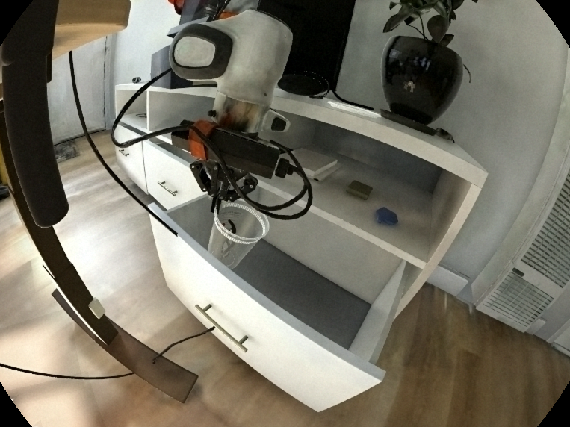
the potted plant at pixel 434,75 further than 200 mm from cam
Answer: Yes.
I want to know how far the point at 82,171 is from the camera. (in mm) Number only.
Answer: 1236
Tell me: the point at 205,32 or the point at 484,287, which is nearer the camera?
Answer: point at 205,32
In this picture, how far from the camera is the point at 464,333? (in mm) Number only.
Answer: 648
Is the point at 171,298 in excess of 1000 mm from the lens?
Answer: No.
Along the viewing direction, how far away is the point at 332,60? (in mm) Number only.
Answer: 556
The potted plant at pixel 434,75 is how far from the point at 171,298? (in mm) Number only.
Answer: 968
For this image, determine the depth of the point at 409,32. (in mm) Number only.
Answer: 561
